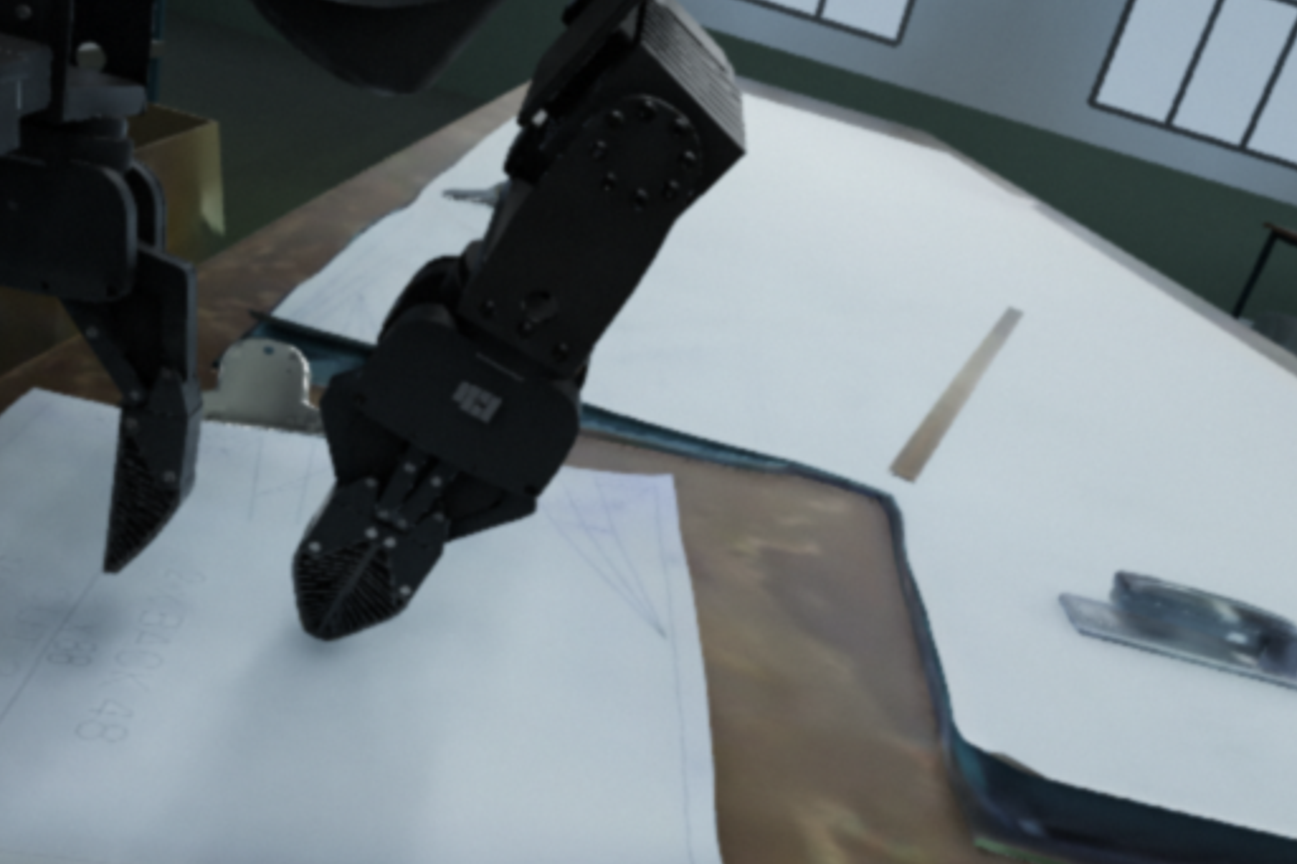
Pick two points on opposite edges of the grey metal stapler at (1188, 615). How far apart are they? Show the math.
True size ≈ 4.7 cm
Endpoints: (1178, 658), (1196, 587)
Apparent size = √((1196 − 1178)² + (658 − 587)²) = 73 px
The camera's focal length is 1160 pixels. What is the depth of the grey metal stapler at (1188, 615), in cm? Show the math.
Distance from the camera = focal length × true size ÷ apparent size = 1160 × 4.7 ÷ 73 = 74.7 cm
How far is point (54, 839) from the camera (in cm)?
35.6
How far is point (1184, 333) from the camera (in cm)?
196.3
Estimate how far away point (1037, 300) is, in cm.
184.8
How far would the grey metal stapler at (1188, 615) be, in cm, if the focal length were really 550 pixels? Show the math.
Distance from the camera = focal length × true size ÷ apparent size = 550 × 4.7 ÷ 73 = 35.4 cm
